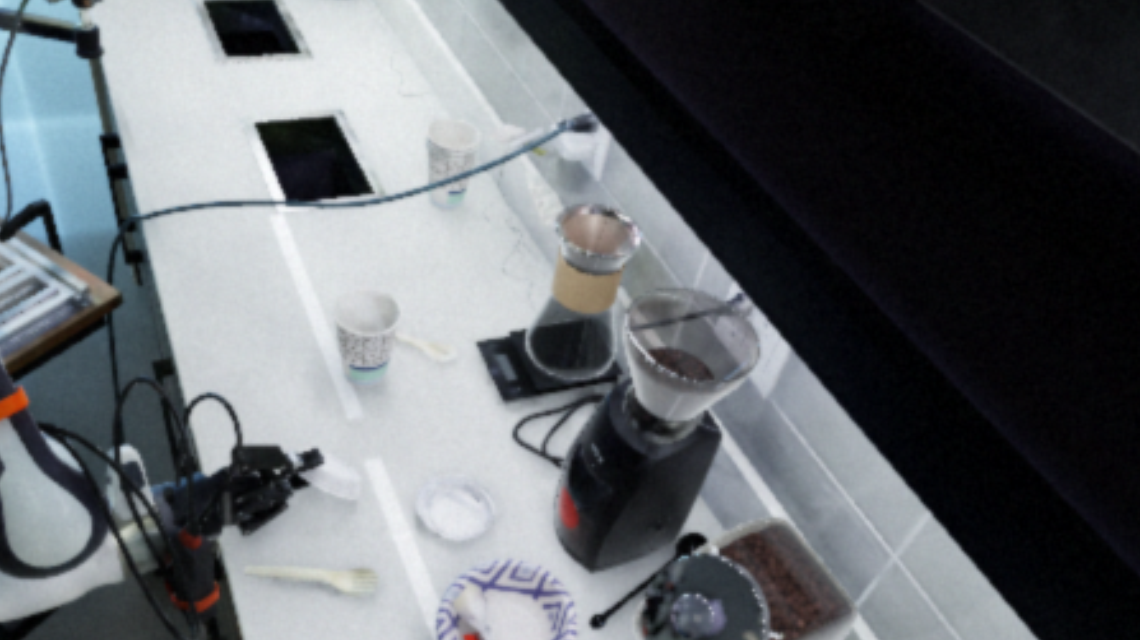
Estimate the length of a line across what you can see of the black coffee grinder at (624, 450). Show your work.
Real span ≈ 15.3 cm
Edges: (580, 431), (703, 484)
Span in pixels = √((703 − 580)² + (484 − 431)²) = 134 px
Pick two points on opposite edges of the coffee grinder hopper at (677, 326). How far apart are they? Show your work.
Real span ≈ 13.7 cm
Edges: (630, 303), (754, 365)
Span in pixels = √((754 − 630)² + (365 − 303)²) = 139 px
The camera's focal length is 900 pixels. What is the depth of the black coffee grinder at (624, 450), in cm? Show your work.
Distance from the camera = focal length × real span ÷ span in pixels = 900 × 15.3 ÷ 134 = 102.8 cm
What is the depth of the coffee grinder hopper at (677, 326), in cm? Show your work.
Distance from the camera = focal length × real span ÷ span in pixels = 900 × 13.7 ÷ 139 = 88.7 cm
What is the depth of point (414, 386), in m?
1.24
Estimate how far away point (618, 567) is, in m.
1.09
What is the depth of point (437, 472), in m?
1.14
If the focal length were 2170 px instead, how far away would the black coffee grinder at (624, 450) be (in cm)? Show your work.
Distance from the camera = focal length × real span ÷ span in pixels = 2170 × 15.3 ÷ 134 = 247.8 cm
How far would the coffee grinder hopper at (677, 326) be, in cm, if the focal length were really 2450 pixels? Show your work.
Distance from the camera = focal length × real span ÷ span in pixels = 2450 × 13.7 ÷ 139 = 241.5 cm
